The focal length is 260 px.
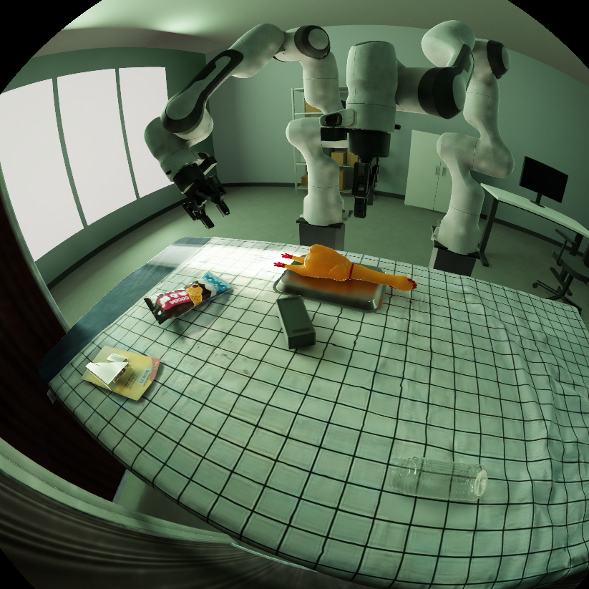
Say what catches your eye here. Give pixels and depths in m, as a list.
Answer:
- clear plastic jar (427, 478): 0.213 m
- yellow carded tool package (132, 366): 0.423 m
- rubber chicken (343, 270): 0.563 m
- dark grey box (292, 314): 0.474 m

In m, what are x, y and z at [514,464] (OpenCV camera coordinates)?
(0.326, 0.241, 0.228)

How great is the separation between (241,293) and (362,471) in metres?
0.453

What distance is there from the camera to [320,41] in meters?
0.461

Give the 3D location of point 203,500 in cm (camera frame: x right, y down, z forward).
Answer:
(-11.8, 25.3, 24.1)

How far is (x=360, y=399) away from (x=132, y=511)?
45.5 centimetres

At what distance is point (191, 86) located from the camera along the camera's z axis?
426 mm

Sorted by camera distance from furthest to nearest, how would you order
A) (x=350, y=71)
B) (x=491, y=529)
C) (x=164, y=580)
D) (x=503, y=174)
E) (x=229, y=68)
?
(x=503, y=174)
(x=229, y=68)
(x=350, y=71)
(x=491, y=529)
(x=164, y=580)

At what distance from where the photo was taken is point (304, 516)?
0.748 feet

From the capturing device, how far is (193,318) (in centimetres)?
53.8

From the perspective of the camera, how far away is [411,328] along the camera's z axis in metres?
0.480

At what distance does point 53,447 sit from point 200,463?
0.693 m

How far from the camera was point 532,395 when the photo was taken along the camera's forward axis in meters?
0.303

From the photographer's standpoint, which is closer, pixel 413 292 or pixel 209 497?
pixel 209 497

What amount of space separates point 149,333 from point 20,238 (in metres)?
0.483

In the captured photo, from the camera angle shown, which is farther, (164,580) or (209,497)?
(209,497)

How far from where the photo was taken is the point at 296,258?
25.48 inches

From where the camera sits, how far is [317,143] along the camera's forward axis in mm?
769
